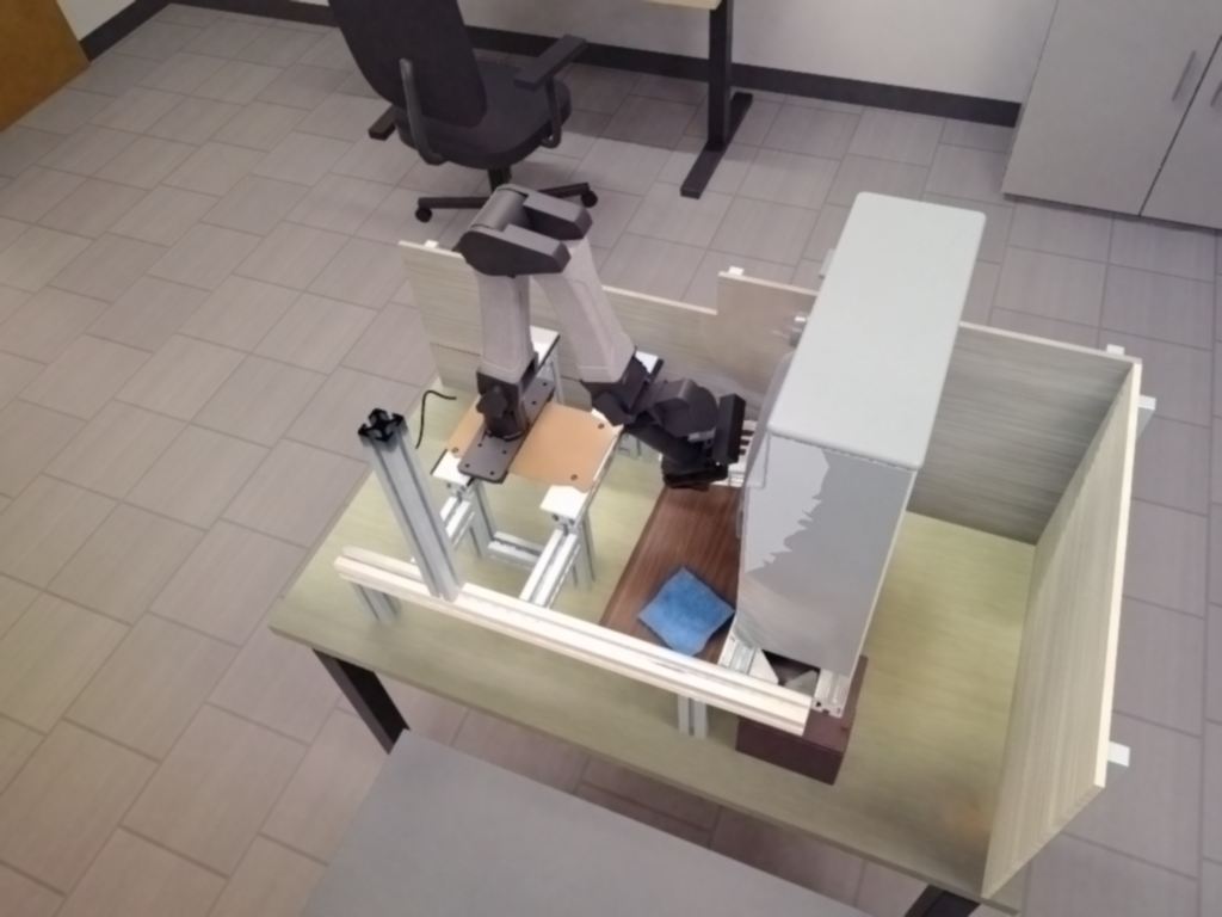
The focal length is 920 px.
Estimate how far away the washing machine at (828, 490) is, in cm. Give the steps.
True size ≈ 56.3 cm
Endpoints: (775, 653), (924, 201)
Size in pixels = √((924 - 775)² + (653 - 201)²) = 476 px
Distance = focal length · true size / size in pixels = 920 · 56.3 / 476 = 108.8 cm
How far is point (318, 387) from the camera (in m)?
2.81
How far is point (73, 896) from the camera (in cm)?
193.7
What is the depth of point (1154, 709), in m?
2.02
